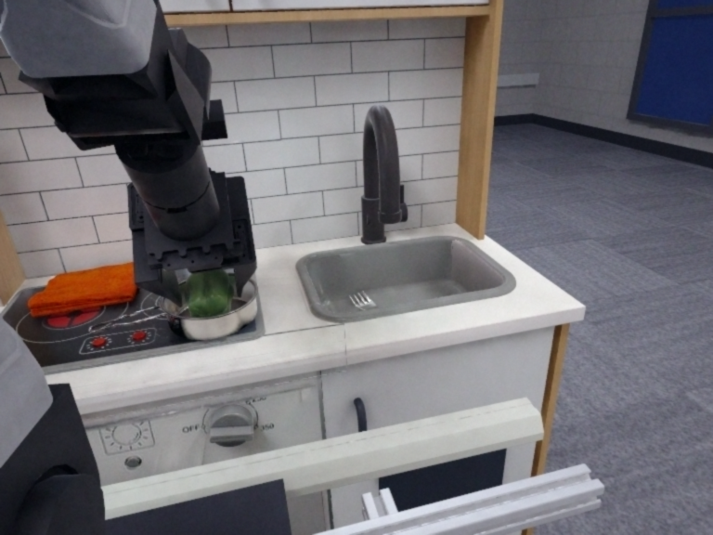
(1) Which is closer to where the photo was taken from, the oven knob or the orange folded cloth?
A: the oven knob
B: the orange folded cloth
Solution: A
(2) How far should the jaws open to grab the oven knob?
A: 4.0 cm
B: 1.4 cm
C: 2.3 cm
D: 0.8 cm
Solution: A
